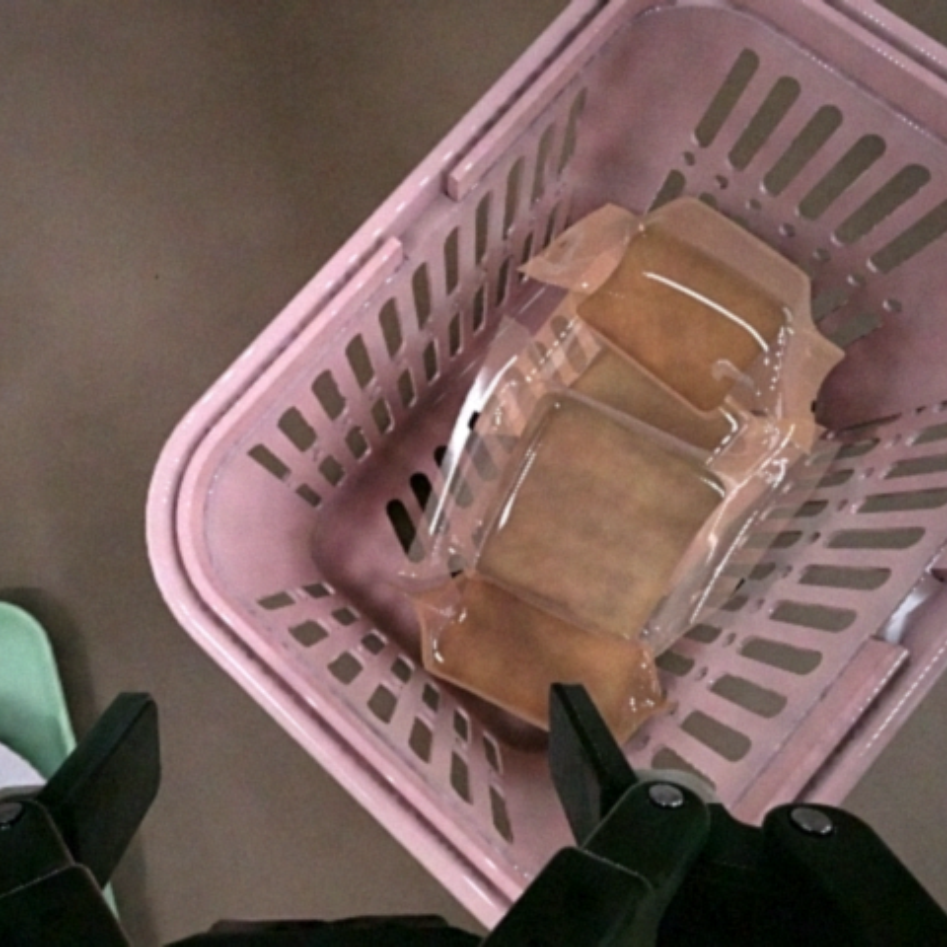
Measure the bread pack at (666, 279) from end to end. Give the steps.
Actual size ≈ 12.2 cm
Edge pixels: (584, 217), (816, 393)
Apparent size = √((816 − 584)² + (393 − 217)²) = 291 px
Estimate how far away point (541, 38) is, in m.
0.209
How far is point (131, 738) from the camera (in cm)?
13.1
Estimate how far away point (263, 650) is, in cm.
18.6
